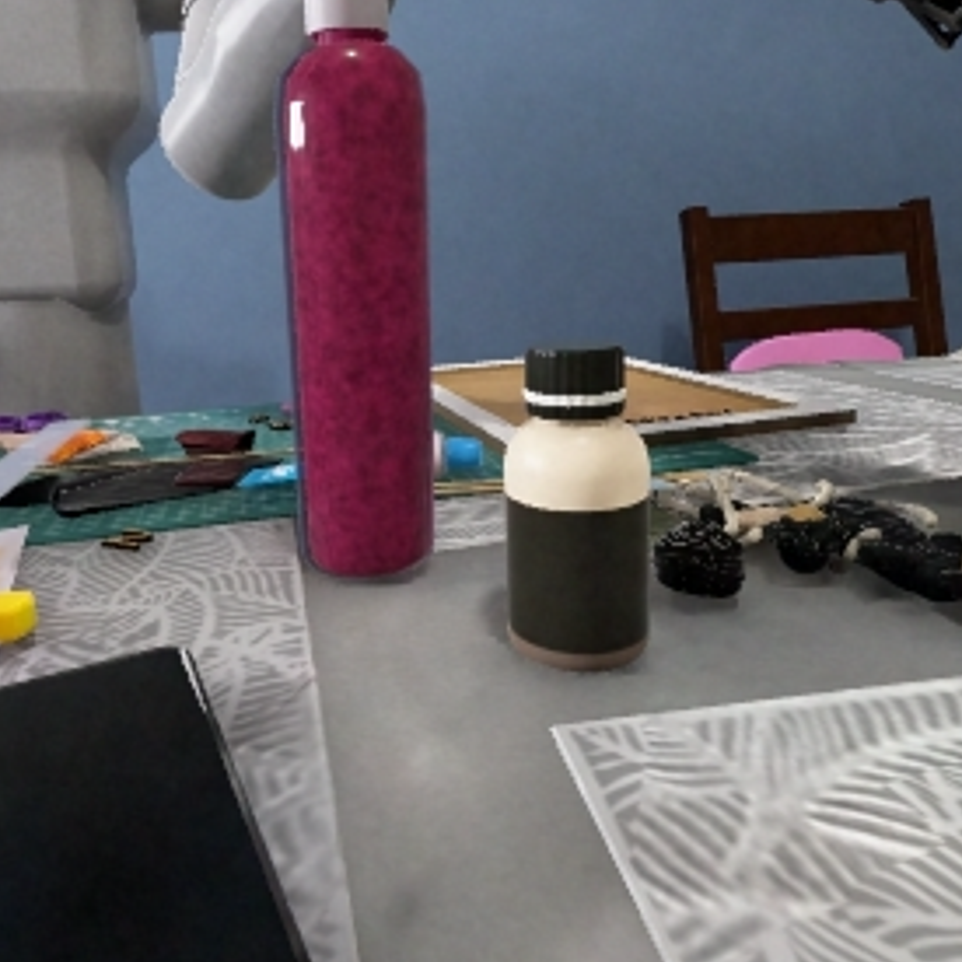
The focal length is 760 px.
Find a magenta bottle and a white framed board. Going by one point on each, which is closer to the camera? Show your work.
Magenta bottle: at (372, 96), depth ≈ 24.9 cm
White framed board: at (757, 404), depth ≈ 54.4 cm
Compare the depths: 24.9 < 54.4
Closer: magenta bottle
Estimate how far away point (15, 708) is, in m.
0.20
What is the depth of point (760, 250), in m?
1.12
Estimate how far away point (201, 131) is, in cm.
50.3
